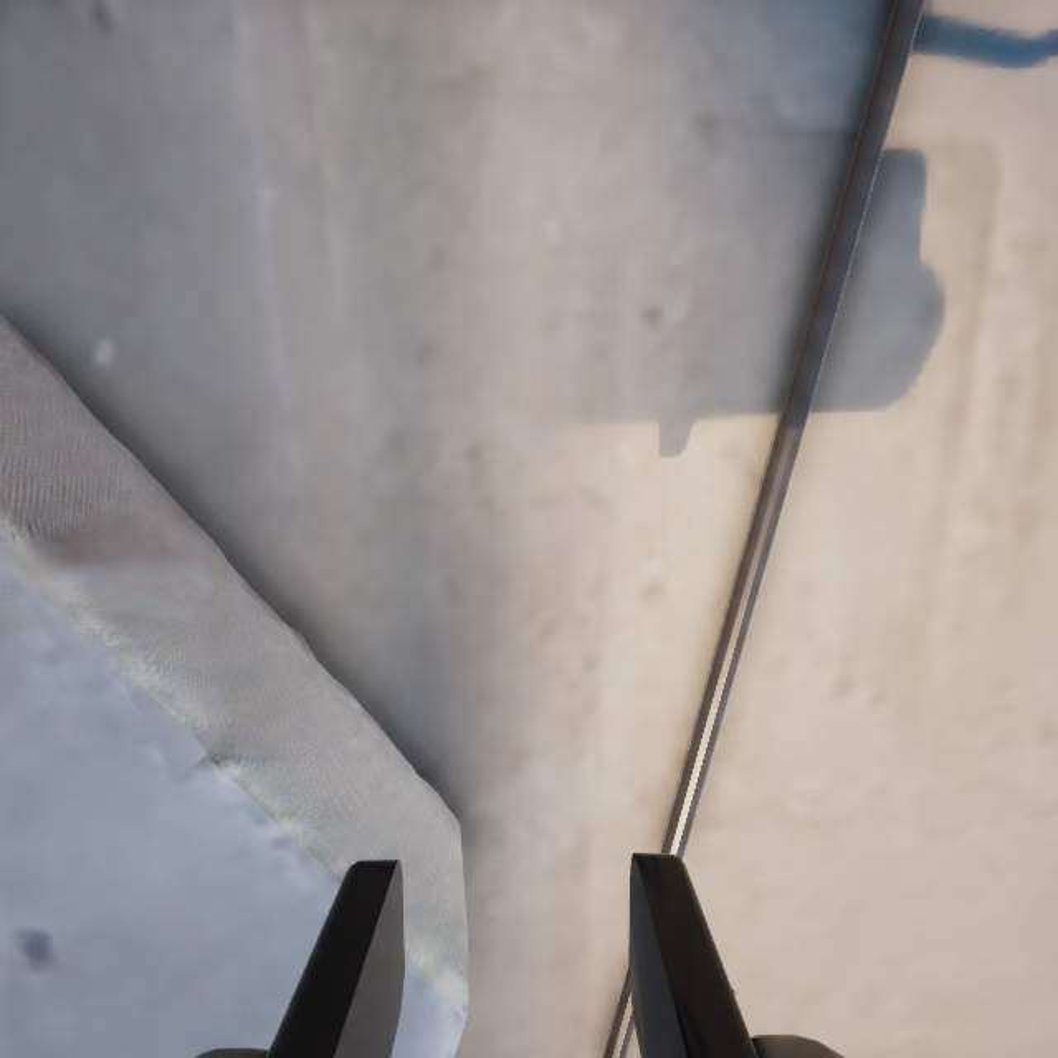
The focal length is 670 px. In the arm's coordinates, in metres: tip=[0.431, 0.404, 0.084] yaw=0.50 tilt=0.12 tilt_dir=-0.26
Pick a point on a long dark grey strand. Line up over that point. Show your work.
Long dark grey strand: at (805, 392)
Spot straight below the gripper: (491, 632)
Error right in the image ≈ 0.089 m
Error up in the image ≈ 0.071 m
Image right, in the arm's axes = (cos(yaw), sin(yaw)) = (cos(0.50), sin(0.50)) = (0.878, 0.479)
Image up, in the arm's axes = (-sin(yaw), cos(yaw)) = (-0.479, 0.878)
Move = error right × image right + error up × image up = 0.089 × (0.878, 0.479) + 0.071 × (-0.479, 0.878) = (0.044, 0.105) m
Goal = tip + move = (0.431, 0.404) + (0.044, 0.105) = (0.475, 0.509) m
Distance to move = √(0.044² + 0.105²) = 0.114 m
Lined up to begin with (within 0.02 m)? 0.114 ≥ 0.02, so no
